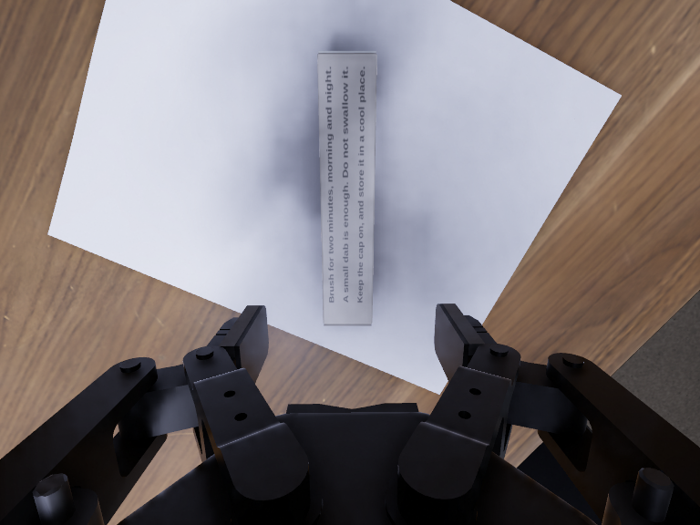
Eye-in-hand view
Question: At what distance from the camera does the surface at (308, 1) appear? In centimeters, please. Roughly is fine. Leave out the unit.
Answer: 20

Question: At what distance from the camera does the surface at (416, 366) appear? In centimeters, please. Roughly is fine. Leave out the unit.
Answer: 26

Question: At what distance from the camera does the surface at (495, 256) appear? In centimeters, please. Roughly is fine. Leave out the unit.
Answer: 24

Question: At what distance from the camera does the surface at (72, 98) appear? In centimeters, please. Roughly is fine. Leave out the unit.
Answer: 22

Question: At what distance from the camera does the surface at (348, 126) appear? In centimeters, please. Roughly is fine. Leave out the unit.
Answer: 19

